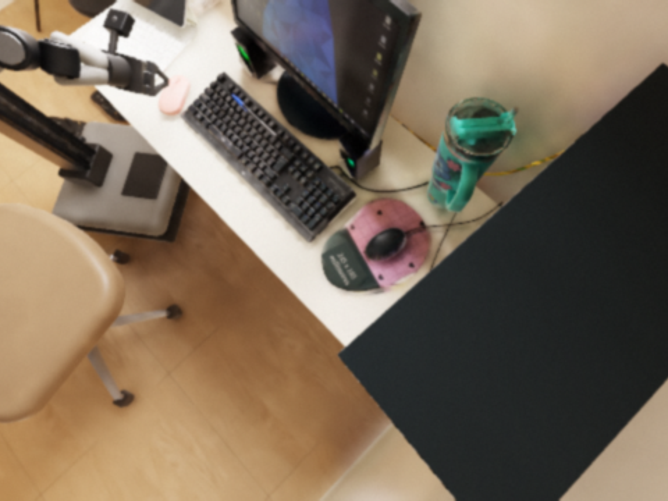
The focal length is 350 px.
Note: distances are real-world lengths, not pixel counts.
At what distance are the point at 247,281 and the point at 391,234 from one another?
0.99m

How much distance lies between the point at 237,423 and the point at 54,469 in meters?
0.72

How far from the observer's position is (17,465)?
1.45m

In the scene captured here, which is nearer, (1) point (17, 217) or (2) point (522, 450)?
(2) point (522, 450)

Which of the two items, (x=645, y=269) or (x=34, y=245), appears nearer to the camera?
(x=645, y=269)

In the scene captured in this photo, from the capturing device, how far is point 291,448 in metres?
1.38

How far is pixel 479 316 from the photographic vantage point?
0.972 feet

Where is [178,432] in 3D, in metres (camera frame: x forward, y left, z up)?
(1.428, 0.613, -0.723)

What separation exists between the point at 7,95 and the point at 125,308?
85.7 cm

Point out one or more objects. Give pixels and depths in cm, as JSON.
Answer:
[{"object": "pink mouse", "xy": [173, 105], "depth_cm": 85.9}, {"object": "teal tumbler", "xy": [455, 181], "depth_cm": 60.6}, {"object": "black keyboard", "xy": [304, 196], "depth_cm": 75.4}, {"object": "desk chair", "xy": [64, 294], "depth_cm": 110.2}]

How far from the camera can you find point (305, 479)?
1.34 metres

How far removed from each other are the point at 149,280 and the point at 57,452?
29.05 inches

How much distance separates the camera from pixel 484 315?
11.66 inches

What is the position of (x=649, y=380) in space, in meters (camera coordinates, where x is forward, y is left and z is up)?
(0.272, -0.261, -0.107)

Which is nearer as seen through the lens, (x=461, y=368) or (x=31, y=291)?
(x=461, y=368)

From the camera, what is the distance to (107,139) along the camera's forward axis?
1.57 m

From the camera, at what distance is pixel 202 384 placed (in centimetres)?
146.5

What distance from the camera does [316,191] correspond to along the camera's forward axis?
0.75 meters
